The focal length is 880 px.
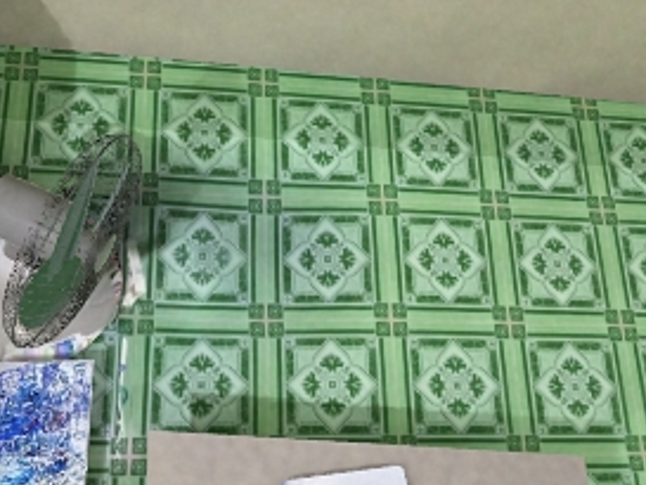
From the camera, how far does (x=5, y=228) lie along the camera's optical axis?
1554 mm

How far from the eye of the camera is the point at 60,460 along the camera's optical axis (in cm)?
178.6

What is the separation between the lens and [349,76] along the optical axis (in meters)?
2.272

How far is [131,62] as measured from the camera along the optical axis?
213.8 centimetres

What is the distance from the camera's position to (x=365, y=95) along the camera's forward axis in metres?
2.267

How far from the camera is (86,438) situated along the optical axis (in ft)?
5.907

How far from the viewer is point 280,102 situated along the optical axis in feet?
7.222

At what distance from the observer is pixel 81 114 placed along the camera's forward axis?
206.9 cm

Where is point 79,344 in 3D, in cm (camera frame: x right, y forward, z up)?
(-52.9, 189.3, -21.7)

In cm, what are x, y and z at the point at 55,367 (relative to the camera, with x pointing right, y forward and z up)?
(-55.8, 182.4, -25.8)
